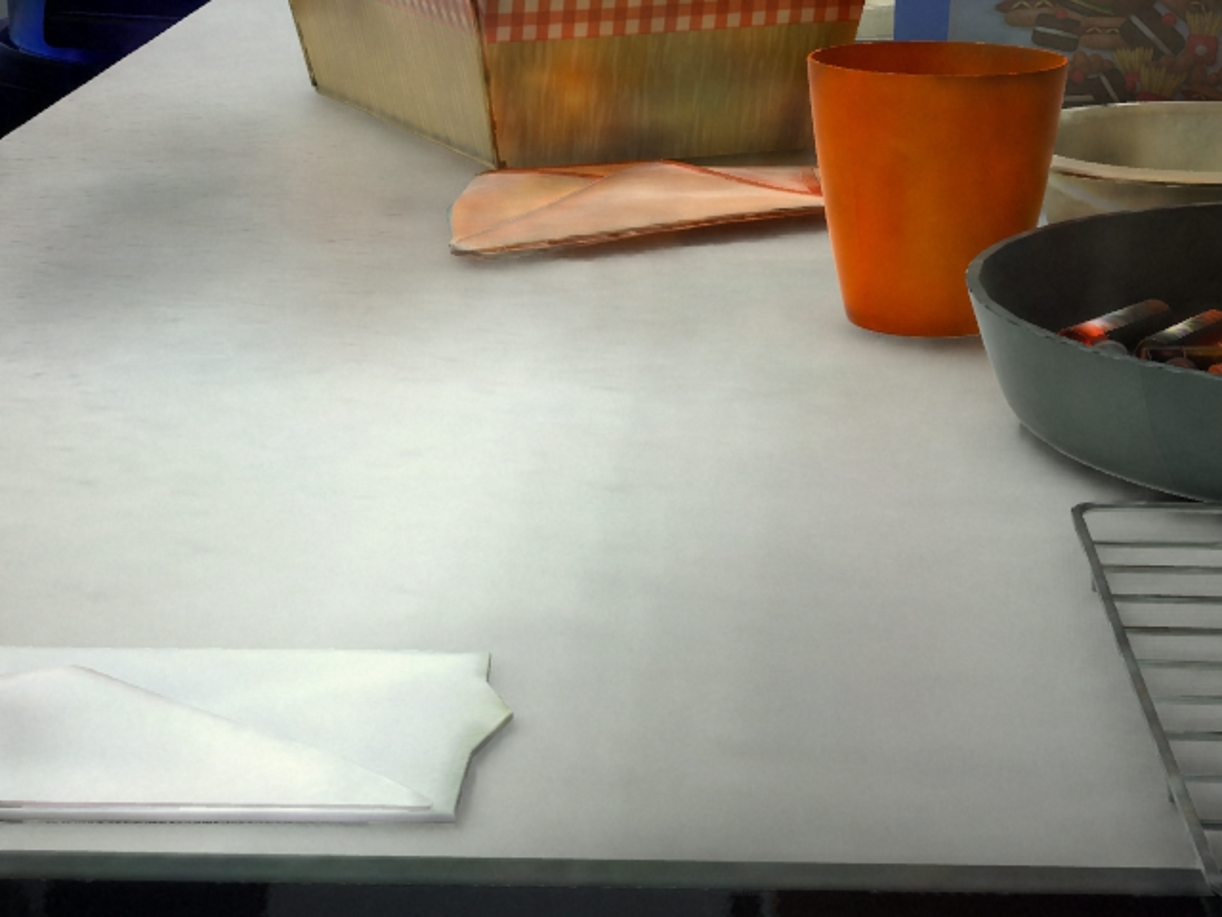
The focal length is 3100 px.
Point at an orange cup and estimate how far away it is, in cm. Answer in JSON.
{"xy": [942, 151], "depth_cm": 89.4}
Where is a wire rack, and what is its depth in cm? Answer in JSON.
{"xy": [1217, 883], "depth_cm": 51.0}
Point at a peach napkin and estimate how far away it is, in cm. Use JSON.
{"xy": [541, 195], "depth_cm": 111.1}
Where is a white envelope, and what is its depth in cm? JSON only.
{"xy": [113, 736], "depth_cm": 57.6}
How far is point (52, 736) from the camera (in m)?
0.576
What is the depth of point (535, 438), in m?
0.811
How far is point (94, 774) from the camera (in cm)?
56.3
